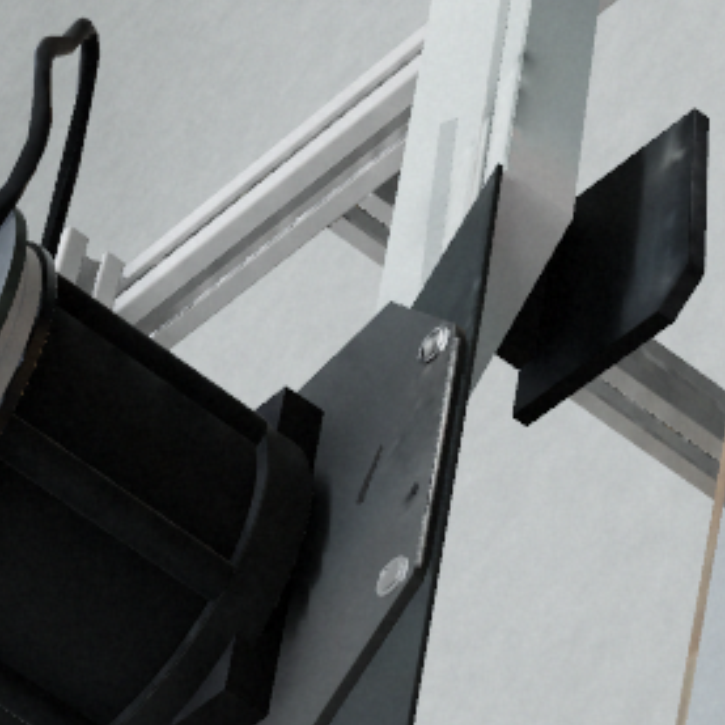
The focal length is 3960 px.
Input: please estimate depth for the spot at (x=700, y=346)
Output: About 200.8 cm.
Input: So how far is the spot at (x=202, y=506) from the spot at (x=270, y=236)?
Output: About 28.2 cm.
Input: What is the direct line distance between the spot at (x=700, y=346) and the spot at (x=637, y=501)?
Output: About 9.2 cm.
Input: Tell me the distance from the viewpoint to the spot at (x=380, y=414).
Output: About 83.0 cm.
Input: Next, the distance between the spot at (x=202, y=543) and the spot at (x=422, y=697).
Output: About 124.9 cm.
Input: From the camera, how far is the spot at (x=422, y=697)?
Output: About 204.1 cm.
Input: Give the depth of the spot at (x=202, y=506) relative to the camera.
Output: About 80.3 cm.
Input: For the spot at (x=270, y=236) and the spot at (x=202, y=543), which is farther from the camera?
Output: The spot at (x=270, y=236).
